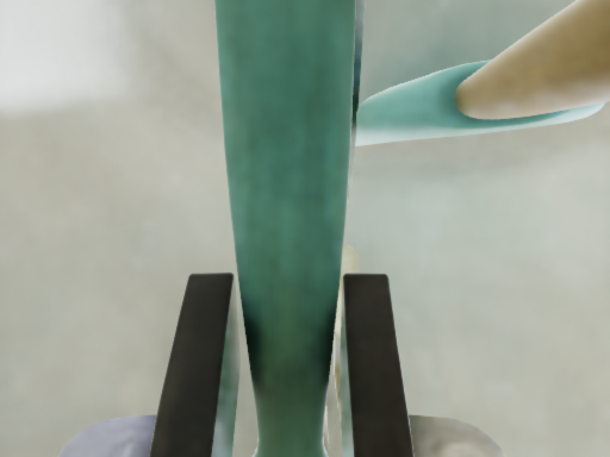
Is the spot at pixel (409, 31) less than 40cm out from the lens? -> yes
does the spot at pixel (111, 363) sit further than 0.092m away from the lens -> yes
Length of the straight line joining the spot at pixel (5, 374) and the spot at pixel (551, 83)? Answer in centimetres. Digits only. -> 12.9
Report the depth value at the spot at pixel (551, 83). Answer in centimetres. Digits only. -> 8.1
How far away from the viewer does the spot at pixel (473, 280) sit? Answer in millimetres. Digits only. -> 218
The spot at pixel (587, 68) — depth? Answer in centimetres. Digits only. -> 7.1
